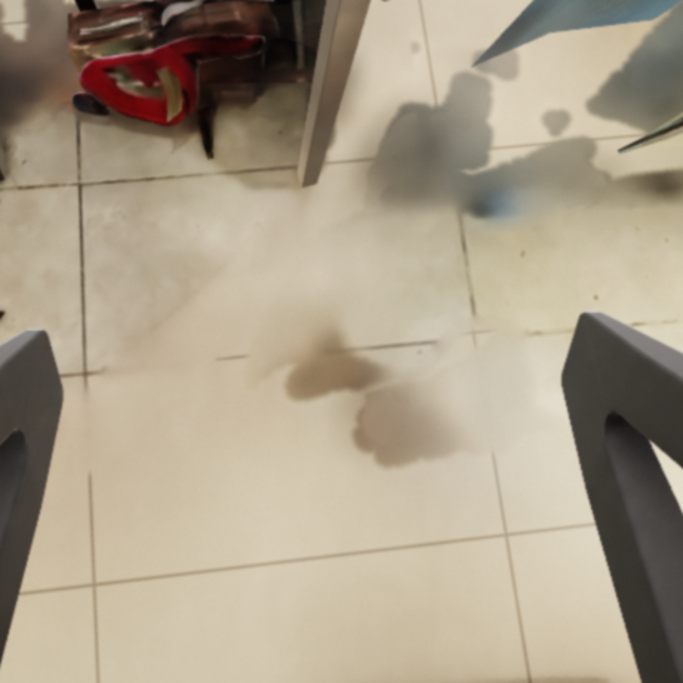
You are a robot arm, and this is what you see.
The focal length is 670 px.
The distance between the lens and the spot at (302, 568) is 1088mm.
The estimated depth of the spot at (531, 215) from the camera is 1186mm.
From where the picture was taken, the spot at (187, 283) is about 1115mm away.
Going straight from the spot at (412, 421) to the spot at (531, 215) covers 415mm.
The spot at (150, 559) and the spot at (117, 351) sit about 326mm from each other.
